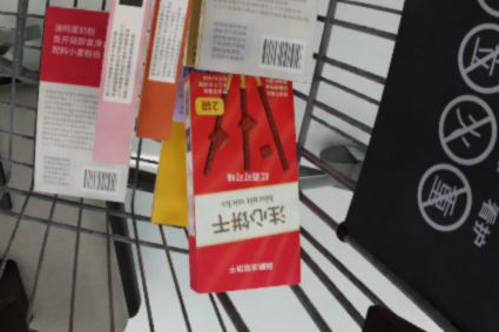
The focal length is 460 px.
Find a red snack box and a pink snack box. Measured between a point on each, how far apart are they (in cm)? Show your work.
Red snack box: at (251, 160), depth ≈ 33.0 cm
Pink snack box: at (120, 123), depth ≈ 28.4 cm
Offset across the image ≈ 8.9 cm
Depth offset = 33.0 - 28.4 = 4.6 cm
Straight-line distance = sqrt(offset across the image^2 + depth offset^2) = sqrt(8.9^2 + 4.6^2) = 10.0 cm
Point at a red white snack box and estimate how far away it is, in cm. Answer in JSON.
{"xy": [264, 13], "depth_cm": 30.2}
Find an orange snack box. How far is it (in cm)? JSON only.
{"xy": [159, 113], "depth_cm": 30.7}
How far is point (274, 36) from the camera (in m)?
0.307
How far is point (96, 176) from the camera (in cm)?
38.2
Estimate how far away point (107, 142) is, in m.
0.288
